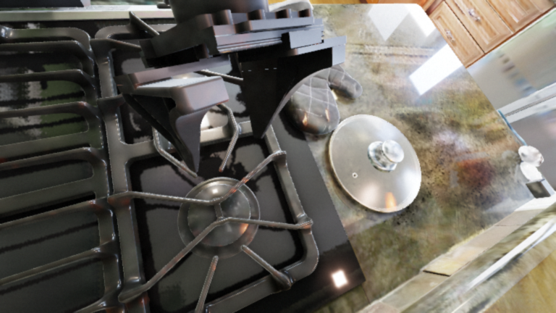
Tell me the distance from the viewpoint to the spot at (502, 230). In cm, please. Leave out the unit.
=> 37.4
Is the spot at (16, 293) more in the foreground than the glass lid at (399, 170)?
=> Yes
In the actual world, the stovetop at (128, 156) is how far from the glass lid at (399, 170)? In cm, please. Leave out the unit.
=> 42.9
